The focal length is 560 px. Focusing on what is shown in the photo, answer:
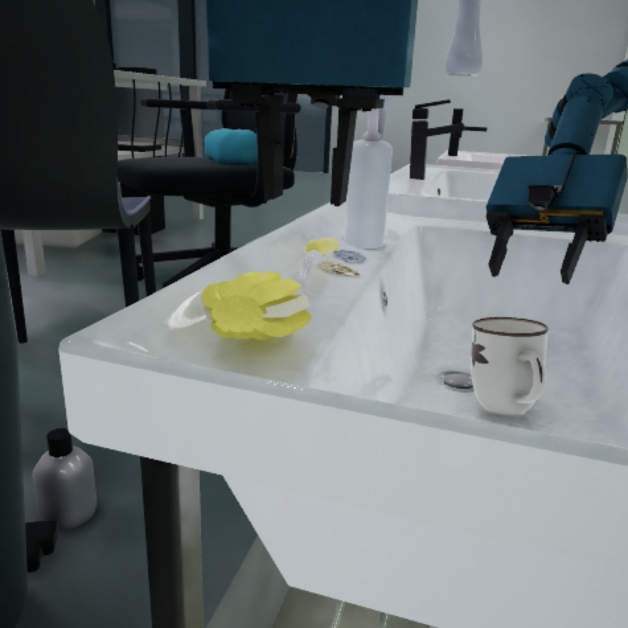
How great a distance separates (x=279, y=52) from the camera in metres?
0.381

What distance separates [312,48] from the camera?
37.4 centimetres

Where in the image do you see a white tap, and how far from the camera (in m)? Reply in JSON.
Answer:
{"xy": [366, 176], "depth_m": 0.627}

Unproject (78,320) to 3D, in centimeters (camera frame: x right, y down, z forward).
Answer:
(-69.6, 2.0, 165.7)

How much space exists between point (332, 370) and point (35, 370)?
1.172m

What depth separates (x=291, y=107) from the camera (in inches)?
62.05

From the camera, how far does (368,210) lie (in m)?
0.640

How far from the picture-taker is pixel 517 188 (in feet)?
2.258

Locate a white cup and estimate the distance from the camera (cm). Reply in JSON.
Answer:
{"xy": [514, 381], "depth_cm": 57.5}

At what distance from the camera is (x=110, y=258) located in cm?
230.6

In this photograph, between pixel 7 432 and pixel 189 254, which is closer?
pixel 7 432

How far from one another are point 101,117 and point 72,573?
71.3cm

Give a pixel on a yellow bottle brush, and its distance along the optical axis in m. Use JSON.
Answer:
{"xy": [276, 312], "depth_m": 0.328}

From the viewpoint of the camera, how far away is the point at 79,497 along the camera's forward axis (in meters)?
0.854

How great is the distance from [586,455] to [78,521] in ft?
2.745

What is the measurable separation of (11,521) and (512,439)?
579 mm

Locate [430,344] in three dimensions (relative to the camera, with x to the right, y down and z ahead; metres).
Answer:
(0.162, 0.042, 0.782)

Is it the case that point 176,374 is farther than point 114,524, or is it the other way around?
point 114,524

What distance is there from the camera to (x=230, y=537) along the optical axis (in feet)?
2.829

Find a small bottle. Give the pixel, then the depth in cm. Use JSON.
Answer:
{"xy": [72, 489], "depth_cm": 84.1}

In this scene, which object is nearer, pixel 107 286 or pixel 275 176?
pixel 275 176
